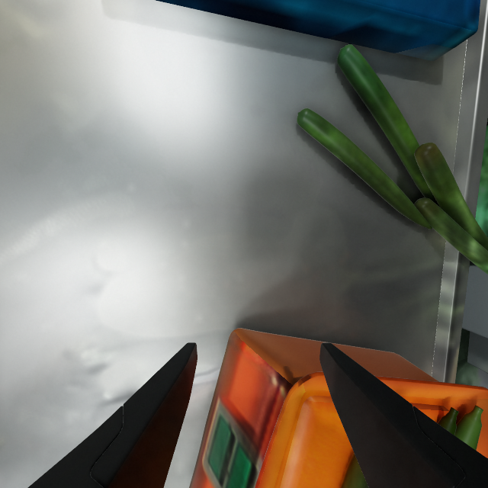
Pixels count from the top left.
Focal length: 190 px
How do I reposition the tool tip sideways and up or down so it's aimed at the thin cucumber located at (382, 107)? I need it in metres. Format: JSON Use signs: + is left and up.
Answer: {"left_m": -0.160, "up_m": 0.179}
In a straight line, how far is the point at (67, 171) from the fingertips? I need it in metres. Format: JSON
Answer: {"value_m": 0.235}
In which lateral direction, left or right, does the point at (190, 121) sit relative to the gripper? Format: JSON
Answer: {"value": "left"}
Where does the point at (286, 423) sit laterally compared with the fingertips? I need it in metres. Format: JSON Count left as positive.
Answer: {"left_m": -0.023}
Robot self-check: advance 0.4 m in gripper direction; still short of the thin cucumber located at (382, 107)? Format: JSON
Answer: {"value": false}
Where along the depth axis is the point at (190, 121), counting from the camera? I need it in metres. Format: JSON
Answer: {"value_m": 0.202}
